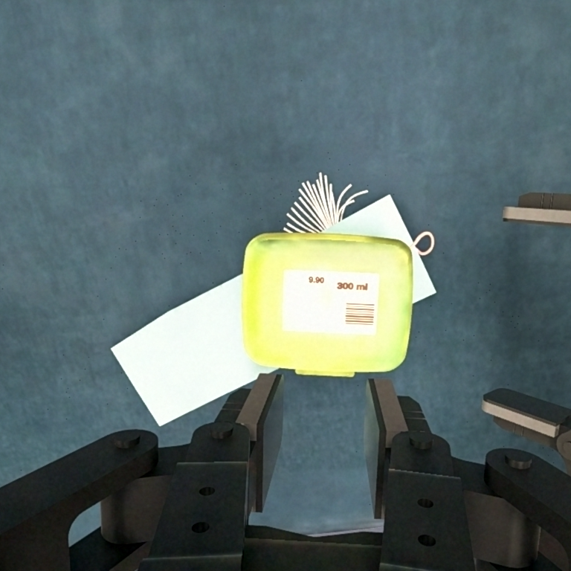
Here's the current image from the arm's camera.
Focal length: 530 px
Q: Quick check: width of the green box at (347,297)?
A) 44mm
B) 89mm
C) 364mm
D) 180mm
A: B
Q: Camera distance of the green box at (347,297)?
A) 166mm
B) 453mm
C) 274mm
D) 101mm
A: C
